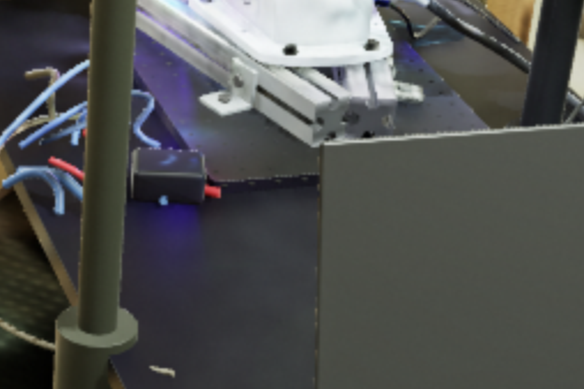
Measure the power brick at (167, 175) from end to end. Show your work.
True size ≈ 6.3 cm
Endpoints: (131, 174), (204, 178)
Size in pixels = √((204 - 131)² + (178 - 174)²) = 73 px
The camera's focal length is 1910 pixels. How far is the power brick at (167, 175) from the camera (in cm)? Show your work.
Distance = focal length · true size / size in pixels = 1910 · 6.3 / 73 = 164.8 cm
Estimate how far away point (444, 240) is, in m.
1.30
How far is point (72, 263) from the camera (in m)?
1.56
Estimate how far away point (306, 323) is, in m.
1.52
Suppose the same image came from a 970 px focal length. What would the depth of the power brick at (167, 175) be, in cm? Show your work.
Distance = focal length · true size / size in pixels = 970 · 6.3 / 73 = 83.7 cm
